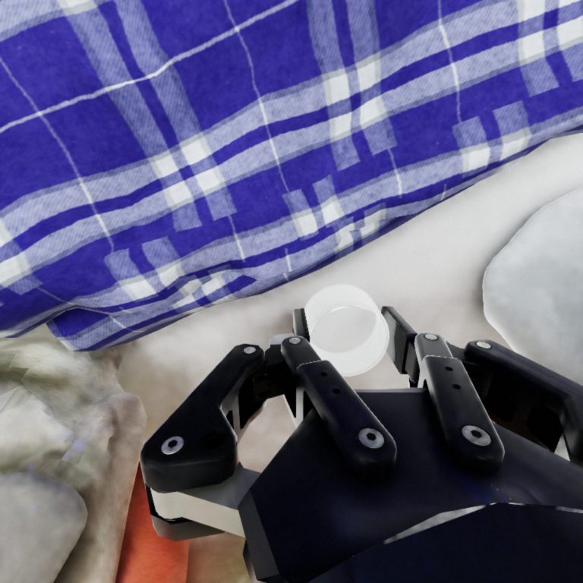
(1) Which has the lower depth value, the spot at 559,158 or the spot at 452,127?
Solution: The spot at 452,127.
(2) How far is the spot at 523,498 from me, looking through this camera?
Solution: 2.4 inches.
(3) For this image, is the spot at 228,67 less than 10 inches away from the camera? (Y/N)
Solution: Y.
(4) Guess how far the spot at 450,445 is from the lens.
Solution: 2.7 inches.
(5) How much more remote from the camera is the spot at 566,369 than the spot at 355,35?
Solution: 0.8 inches.
